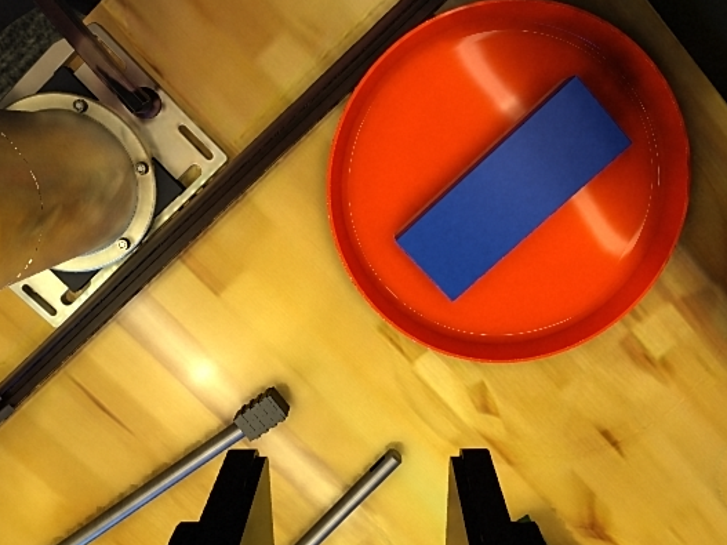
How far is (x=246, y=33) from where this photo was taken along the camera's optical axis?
1.209 ft

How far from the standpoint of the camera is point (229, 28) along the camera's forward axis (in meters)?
0.37

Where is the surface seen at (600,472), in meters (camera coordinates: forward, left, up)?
(0.445, -0.194, -0.162)

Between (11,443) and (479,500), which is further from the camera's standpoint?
(11,443)

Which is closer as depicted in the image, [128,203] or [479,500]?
[479,500]

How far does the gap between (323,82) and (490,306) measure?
0.20m

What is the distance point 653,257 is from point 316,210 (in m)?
0.25

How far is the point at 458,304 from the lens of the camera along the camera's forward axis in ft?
1.34

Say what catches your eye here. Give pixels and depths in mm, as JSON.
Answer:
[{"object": "rod", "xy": [348, 505], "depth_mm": 437}, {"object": "blue rectangular block", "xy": [477, 200], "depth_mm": 361}]

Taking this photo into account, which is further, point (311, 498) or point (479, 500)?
point (311, 498)

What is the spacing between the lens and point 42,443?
443 mm

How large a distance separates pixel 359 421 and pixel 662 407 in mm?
242

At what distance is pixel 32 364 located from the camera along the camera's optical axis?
1.330ft

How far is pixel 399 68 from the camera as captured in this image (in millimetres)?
369

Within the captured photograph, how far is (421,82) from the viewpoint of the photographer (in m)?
0.37

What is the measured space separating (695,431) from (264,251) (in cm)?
37.1

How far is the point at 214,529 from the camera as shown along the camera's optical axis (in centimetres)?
8.4

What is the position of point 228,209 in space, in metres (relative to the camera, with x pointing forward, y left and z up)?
(0.397, 0.099, 0.047)
